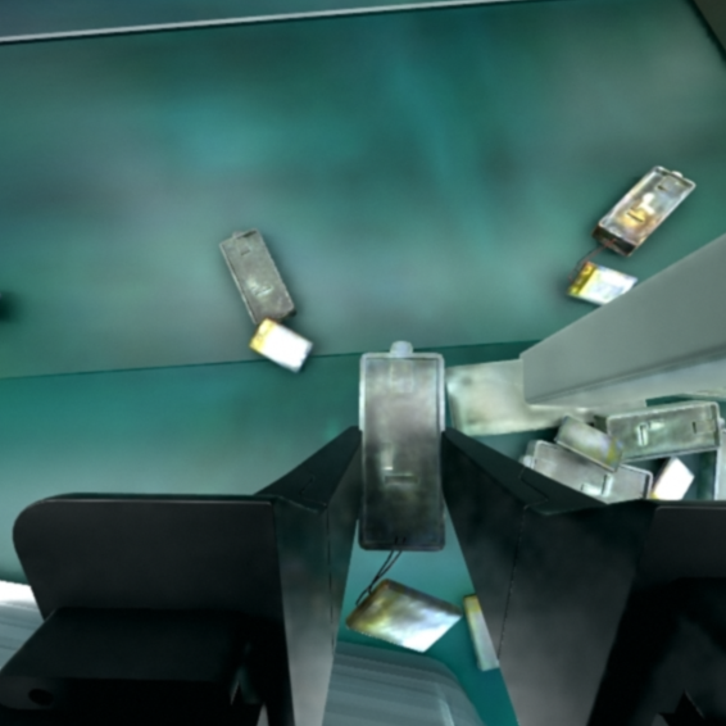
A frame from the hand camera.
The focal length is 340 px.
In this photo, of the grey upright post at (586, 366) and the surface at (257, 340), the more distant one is the surface at (257, 340).
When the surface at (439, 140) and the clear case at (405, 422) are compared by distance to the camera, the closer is the clear case at (405, 422).
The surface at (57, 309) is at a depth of 21.1 centimeters.
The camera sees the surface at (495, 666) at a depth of 15.5 centimeters.
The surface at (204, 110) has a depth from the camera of 24.5 centimeters.
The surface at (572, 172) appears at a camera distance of 22.8 centimeters.
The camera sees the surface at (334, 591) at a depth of 6.4 centimeters.
